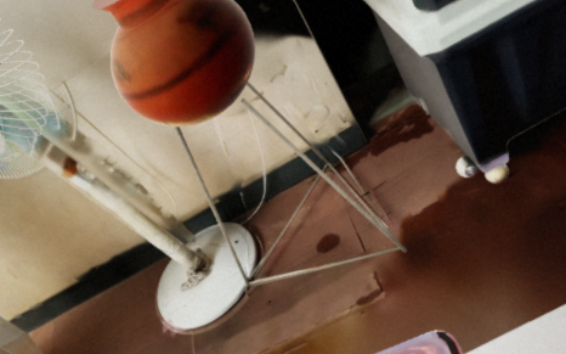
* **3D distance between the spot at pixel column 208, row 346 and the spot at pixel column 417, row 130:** 3 ft
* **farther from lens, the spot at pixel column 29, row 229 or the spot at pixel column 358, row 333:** the spot at pixel column 29, row 229
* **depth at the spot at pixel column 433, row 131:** 6 ft
